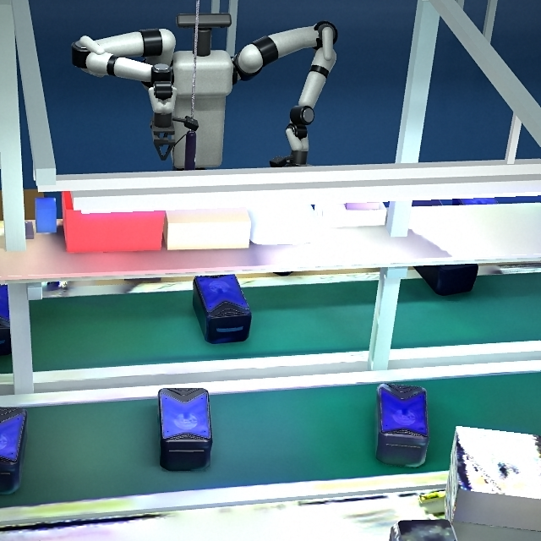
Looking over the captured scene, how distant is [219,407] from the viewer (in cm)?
400.9

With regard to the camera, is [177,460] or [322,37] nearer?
[177,460]

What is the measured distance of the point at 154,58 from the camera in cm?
461.4

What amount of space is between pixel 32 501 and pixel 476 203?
2000 millimetres

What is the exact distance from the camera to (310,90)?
4676 mm

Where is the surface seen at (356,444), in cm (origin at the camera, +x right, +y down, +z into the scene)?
(23.6, 47.8, 391.8)

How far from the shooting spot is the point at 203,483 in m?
3.736

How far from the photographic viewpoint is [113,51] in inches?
177.88

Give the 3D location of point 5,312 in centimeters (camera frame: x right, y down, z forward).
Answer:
(-77.0, 12.2, 414.1)

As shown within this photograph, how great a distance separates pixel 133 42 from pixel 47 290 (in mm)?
835

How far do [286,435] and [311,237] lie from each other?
1.808ft

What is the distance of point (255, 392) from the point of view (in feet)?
13.386

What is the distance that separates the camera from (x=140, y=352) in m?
4.204

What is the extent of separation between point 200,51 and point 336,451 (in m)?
1.492

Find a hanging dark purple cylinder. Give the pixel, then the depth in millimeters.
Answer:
(188, 152), 4496 millimeters

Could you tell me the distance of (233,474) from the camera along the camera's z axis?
3774mm

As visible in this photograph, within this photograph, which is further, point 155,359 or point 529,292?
point 529,292

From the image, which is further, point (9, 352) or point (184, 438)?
point (9, 352)
